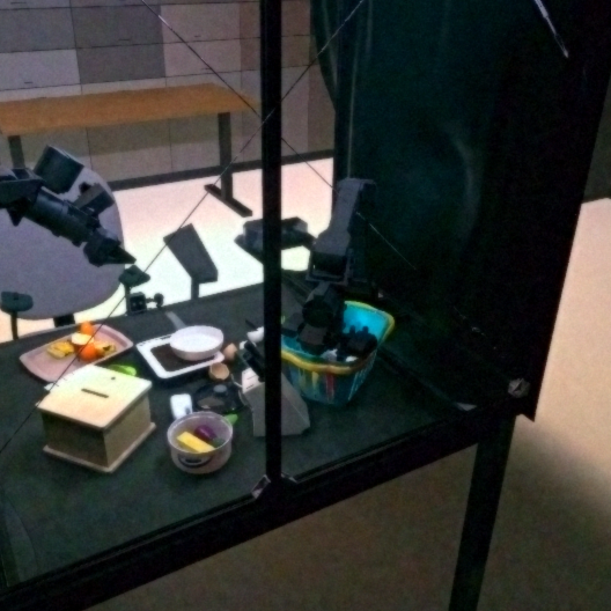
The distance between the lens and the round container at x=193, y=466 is 116 centimeters.
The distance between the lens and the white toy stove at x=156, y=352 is 149 centimeters.
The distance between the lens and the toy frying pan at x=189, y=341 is 152 centimeters.
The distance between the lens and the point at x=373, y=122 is 168 centimeters.
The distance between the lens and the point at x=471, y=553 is 161 centimeters.
